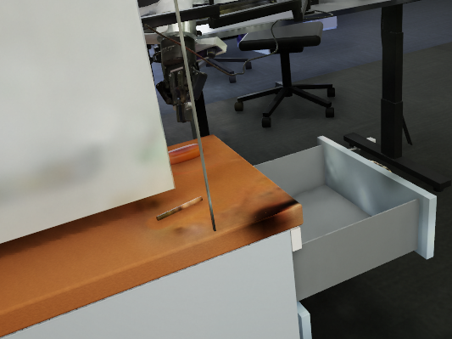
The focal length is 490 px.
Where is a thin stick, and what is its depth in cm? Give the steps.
Location: (170, 211)
Opposite edges: (156, 219), (202, 198)
Apparent span = √((202 − 156)² + (219 − 198)²) = 51 px
Actual span ≈ 8.6 cm
Distance = focal length × actual span ÷ apparent span = 490 × 8.6 ÷ 51 = 82.6 cm
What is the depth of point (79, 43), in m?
0.641
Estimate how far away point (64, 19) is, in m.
0.623
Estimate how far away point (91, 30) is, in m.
0.642
